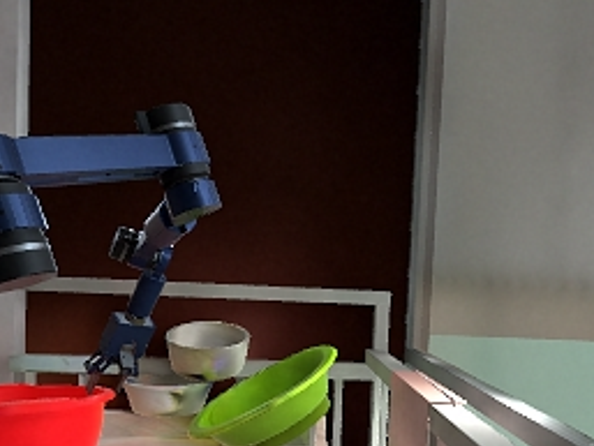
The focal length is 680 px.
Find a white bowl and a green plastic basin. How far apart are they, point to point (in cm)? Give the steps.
White bowl: at (195, 343), depth ≈ 176.8 cm
Green plastic basin: at (255, 414), depth ≈ 134.4 cm
Offset across the image ≈ 25.9 cm
Depth offset = 176.8 − 134.4 = 42.4 cm
Straight-line distance = √(offset across the image² + depth offset²) = √(25.9² + 42.4²) = 49.7 cm
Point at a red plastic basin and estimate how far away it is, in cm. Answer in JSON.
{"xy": [26, 421], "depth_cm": 119.8}
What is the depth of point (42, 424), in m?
1.214
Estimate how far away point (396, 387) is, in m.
1.317
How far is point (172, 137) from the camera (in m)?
0.969
